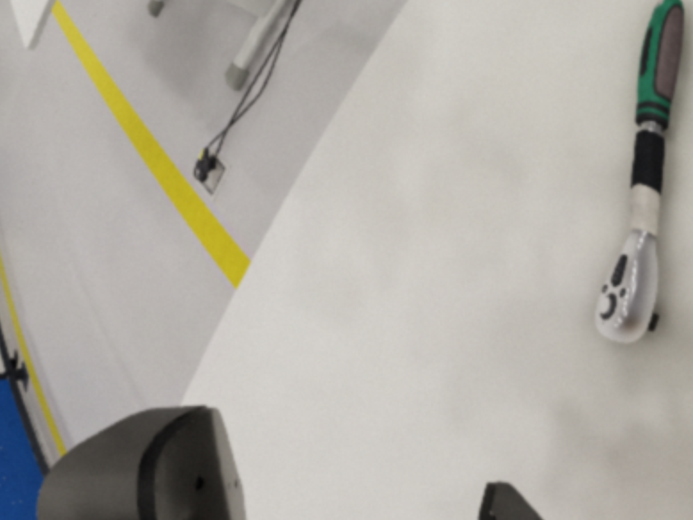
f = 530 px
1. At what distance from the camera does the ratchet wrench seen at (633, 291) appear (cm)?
23.8 centimetres
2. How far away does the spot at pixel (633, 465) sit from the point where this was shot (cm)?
25.7 centimetres
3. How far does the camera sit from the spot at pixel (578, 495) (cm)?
27.5 centimetres
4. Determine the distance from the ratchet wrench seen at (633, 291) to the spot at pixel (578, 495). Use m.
0.132 metres
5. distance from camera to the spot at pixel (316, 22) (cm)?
132.1 centimetres
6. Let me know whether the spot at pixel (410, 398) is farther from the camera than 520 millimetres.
no
